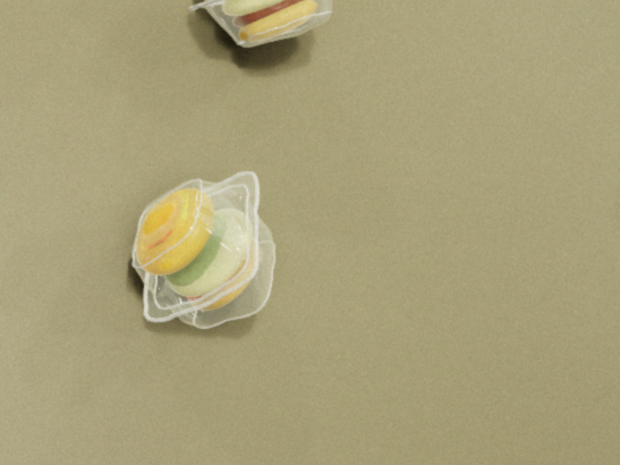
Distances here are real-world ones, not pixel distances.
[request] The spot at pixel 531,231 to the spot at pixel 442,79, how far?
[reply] That's roughly 59 mm.
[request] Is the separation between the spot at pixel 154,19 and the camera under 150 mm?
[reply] no
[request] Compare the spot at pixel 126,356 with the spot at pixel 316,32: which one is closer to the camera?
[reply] It's the spot at pixel 126,356.
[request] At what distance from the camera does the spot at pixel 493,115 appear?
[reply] 382 mm or so.
